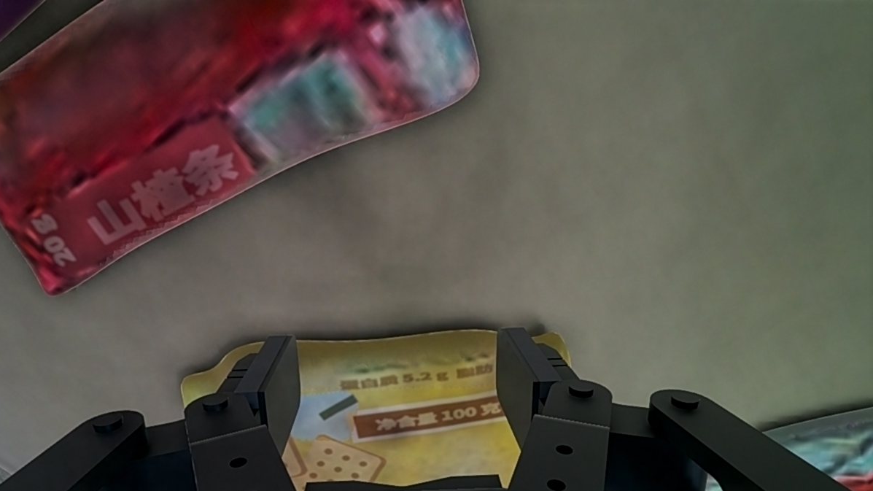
The distance separating the surface at 666,219 from the fingertips is 113 mm.
Measured from the camera, the surface at 122,242 is 173 mm away.
To point right at the surface at 122,242, I need to shift 89 mm left and 29 mm up.
With the gripper as reference, the surface at 754,138 sits to the right.
To point right at the surface at 754,138, the image-frame shift for the gripper is up.
The fingertips would draw even with the surface at 754,138 after a forward move of 44 mm.
